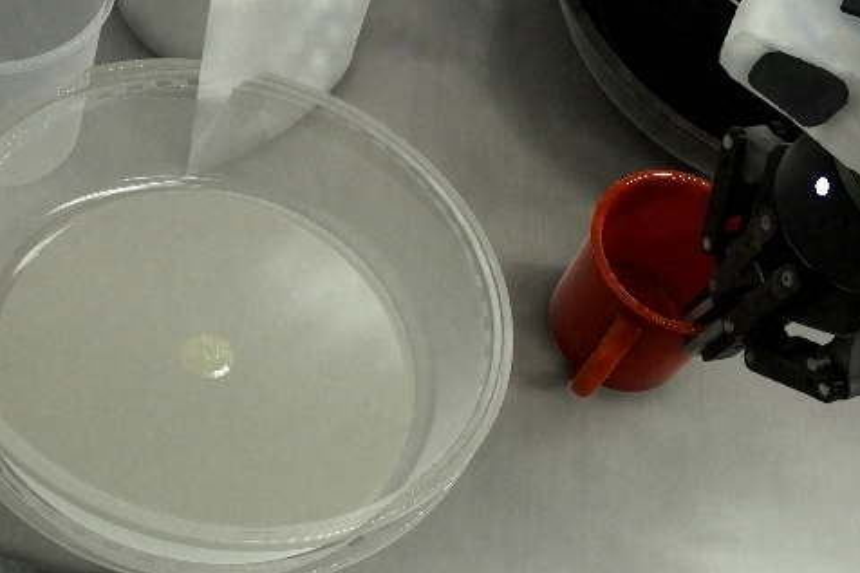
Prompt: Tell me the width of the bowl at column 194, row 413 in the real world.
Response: 10.2 in

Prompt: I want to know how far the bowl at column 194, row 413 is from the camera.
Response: 22.1 in

